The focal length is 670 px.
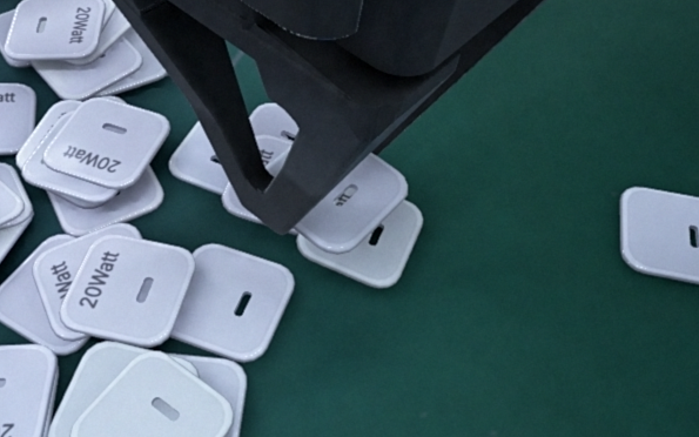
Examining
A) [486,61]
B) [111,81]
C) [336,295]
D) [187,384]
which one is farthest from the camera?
[486,61]

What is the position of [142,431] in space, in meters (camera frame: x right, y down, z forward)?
(-0.049, 0.051, 0.154)

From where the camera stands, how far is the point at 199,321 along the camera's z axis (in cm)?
17.8

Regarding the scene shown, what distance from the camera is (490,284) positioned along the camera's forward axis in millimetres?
193

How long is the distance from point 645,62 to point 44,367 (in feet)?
0.733

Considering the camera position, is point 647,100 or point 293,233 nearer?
point 293,233

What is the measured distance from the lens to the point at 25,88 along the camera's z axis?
0.224 meters

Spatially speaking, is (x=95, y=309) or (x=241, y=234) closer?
(x=95, y=309)

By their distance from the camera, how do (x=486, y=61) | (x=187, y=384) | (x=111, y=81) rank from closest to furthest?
(x=187, y=384), (x=111, y=81), (x=486, y=61)

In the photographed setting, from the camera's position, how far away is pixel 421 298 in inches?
7.45

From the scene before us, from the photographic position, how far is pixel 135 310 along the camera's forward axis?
0.174 meters

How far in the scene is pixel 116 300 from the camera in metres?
0.176

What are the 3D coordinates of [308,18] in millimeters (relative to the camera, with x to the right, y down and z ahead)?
(-4, -19, 67)

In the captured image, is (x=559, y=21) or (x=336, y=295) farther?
(x=559, y=21)

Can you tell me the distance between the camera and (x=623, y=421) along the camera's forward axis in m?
0.172

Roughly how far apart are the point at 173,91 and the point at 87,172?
1.99 inches

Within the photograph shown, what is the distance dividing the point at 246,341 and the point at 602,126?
0.140 meters

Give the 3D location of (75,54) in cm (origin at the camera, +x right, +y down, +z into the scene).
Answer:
(-9.1, -5.4, 22.1)

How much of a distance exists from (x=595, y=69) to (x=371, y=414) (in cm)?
15.3

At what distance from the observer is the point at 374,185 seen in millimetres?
170

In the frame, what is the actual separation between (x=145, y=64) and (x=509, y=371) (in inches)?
6.15

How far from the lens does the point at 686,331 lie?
18.9 cm

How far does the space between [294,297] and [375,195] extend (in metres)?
0.040
